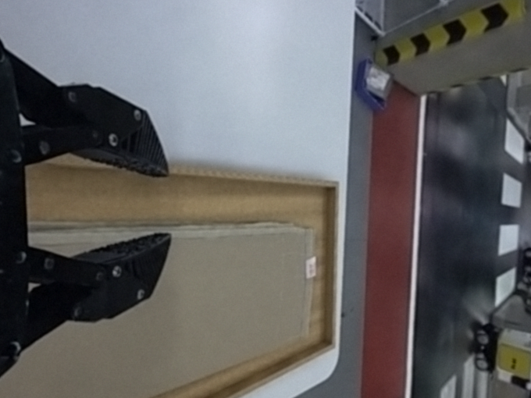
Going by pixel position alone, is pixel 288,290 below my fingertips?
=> Yes.
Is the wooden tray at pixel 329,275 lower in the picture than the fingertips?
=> Yes.
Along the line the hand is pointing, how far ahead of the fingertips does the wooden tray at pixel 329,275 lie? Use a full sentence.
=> The gripper's remaining advance to be level with the wooden tray at pixel 329,275 is 26.1 cm.
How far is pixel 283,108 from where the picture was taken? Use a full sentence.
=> The depth at pixel 283,108 is 39.4 cm.
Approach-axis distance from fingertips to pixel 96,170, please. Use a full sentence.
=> In the gripper's forward direction, the gap from the tips to pixel 96,170 measures 3.9 cm.
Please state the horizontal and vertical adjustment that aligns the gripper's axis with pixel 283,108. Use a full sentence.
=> The in-plane displacement from the gripper axis to pixel 283,108 amounts to 6.9 cm to the right and 12.9 cm up.
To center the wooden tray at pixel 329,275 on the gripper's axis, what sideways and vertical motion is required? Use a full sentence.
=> To line the gripper up with the wooden tray at pixel 329,275 in its own frame, it should move 13.7 cm to the right and 10.8 cm down.
